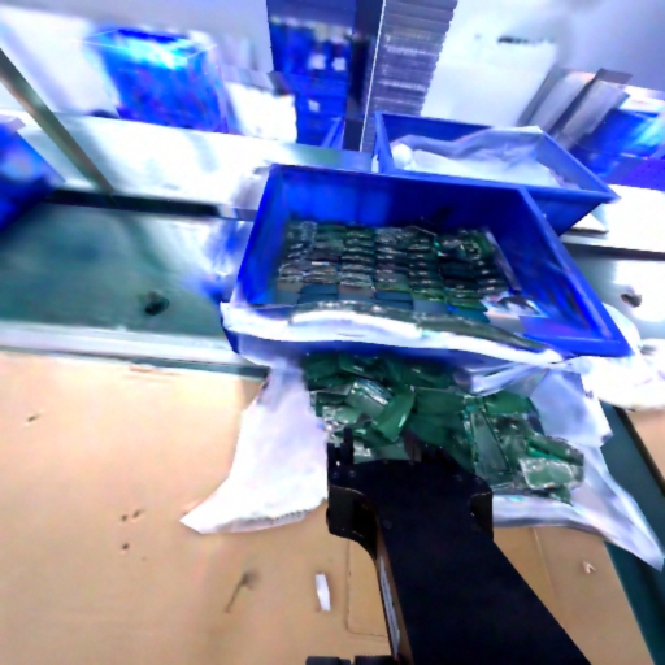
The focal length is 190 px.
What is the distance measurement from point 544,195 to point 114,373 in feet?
3.34

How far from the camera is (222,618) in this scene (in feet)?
0.69

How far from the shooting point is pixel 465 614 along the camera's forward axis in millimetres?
53

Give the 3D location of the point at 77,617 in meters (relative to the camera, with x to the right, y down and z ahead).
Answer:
(-0.268, 0.299, 0.202)

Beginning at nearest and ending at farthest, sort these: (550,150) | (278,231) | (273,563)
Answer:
1. (273,563)
2. (278,231)
3. (550,150)

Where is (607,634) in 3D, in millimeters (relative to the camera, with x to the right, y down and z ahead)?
(325, 357, 228)

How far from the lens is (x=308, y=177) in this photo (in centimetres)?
42.6

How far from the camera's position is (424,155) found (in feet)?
2.41

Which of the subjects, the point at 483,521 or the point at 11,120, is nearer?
the point at 483,521

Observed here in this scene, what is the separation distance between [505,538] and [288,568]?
0.28 metres

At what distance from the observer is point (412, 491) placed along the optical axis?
9.8 centimetres

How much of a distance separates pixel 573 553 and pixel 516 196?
67.7cm

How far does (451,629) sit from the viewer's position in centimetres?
5.1

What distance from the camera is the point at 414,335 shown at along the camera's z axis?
0.25m

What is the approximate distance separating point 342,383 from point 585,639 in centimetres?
40.1

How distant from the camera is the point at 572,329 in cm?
34.4

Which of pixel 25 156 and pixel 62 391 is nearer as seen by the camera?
pixel 62 391
